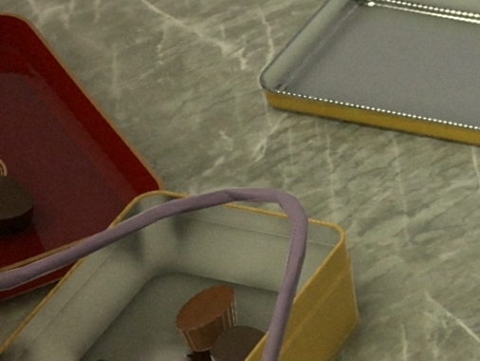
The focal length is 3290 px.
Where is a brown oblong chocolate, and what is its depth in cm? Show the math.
Pixel: (215, 301)
Edge pixels: (183, 339), (234, 290)
Size in pixels = √((234 - 183)² + (339 - 290)²) = 71 px
Actual size ≈ 3.5 cm
Depth = focal length · actual size / size in pixels = 3290 · 3.5 / 71 = 162.2 cm
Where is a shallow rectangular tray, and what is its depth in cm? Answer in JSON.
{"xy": [395, 57], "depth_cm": 177.0}
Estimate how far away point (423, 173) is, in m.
1.68
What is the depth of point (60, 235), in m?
1.65
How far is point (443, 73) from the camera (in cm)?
175.2
